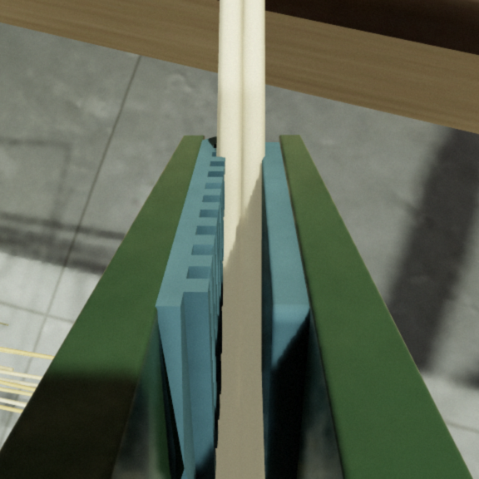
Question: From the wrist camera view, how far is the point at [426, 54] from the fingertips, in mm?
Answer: 164 mm

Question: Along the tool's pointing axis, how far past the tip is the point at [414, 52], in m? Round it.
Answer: 0.15 m

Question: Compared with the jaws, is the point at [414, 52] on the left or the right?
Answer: right

